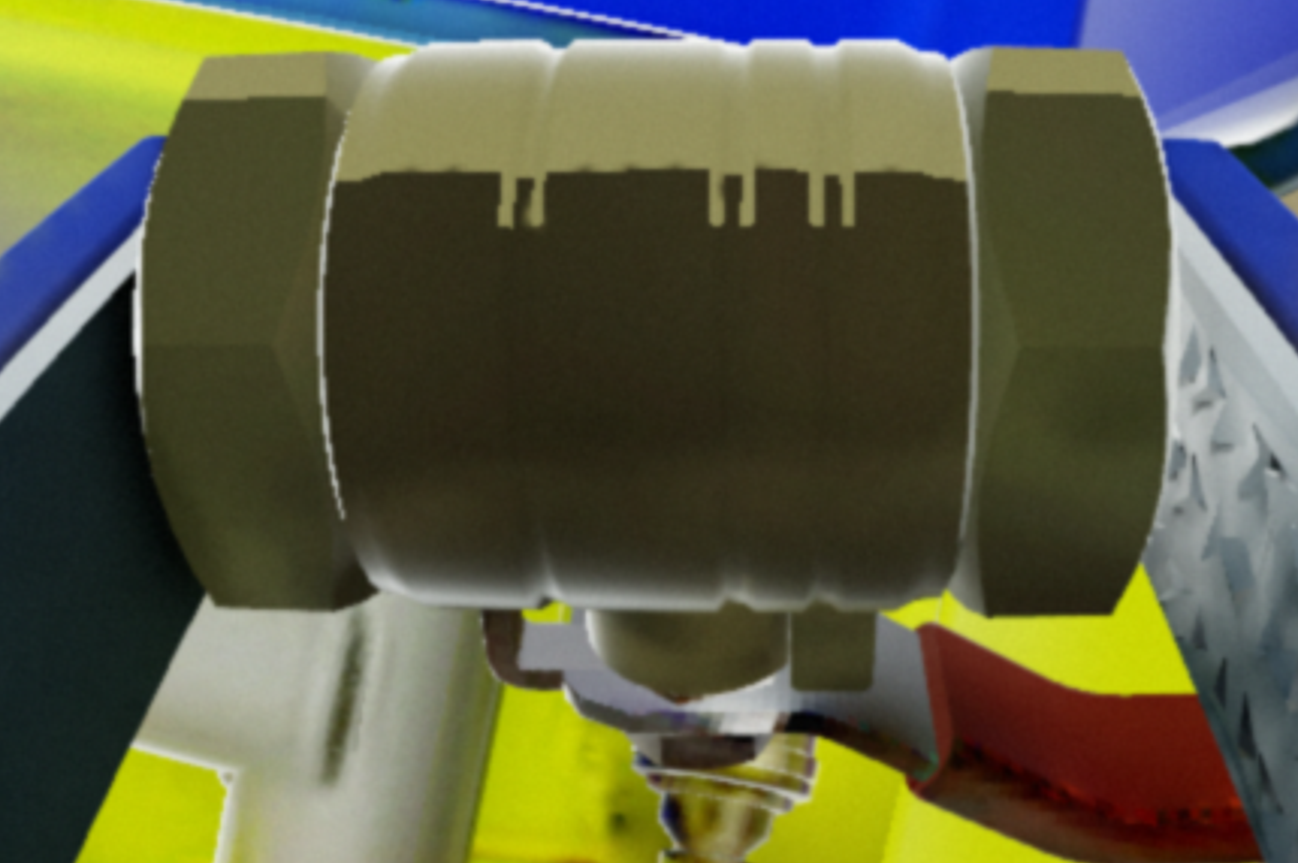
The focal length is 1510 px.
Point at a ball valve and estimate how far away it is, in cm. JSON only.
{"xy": [870, 378], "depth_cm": 6.7}
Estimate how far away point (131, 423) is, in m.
0.068
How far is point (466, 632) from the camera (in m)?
0.174
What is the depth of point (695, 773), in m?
0.170
